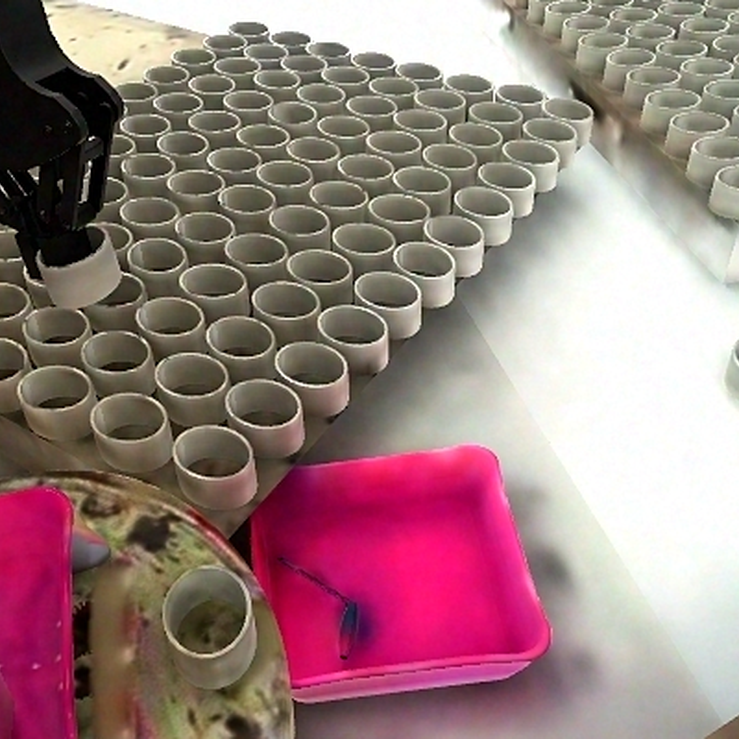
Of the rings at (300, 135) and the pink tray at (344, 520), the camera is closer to the pink tray.
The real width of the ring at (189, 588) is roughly 0.027 meters.
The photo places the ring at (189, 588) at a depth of 0.302 meters.
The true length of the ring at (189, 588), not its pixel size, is 0.038 meters.
